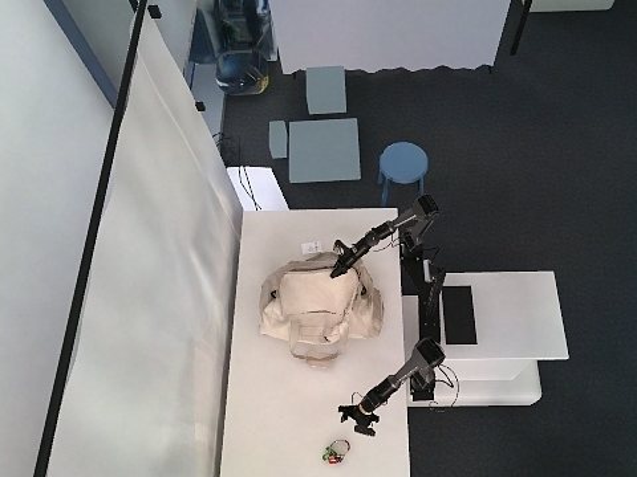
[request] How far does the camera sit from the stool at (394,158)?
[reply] About 317 cm.
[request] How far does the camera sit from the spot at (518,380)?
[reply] About 277 cm.
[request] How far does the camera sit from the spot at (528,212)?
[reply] About 343 cm.
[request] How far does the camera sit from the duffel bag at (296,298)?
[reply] About 235 cm.
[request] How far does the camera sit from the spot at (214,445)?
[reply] About 230 cm.
